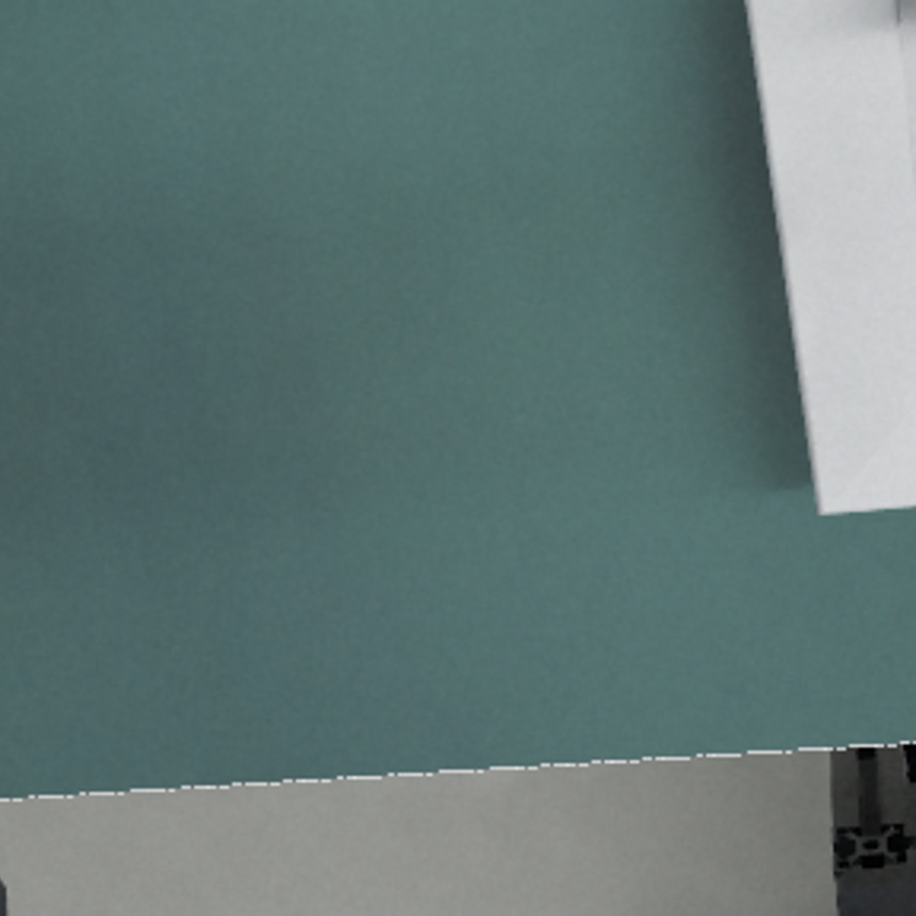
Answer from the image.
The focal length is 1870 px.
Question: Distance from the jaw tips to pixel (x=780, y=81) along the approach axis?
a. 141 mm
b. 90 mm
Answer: a

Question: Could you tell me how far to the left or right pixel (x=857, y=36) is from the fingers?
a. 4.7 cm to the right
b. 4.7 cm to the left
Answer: a

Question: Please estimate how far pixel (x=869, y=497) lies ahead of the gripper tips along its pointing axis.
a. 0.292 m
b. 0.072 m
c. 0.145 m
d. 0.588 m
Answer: c

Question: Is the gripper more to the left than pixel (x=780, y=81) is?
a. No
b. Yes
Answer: b

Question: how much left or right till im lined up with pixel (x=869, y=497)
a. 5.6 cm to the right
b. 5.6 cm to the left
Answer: a

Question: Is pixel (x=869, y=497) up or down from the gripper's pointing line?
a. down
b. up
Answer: a

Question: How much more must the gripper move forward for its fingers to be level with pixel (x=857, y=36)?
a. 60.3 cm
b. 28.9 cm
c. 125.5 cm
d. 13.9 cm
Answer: d

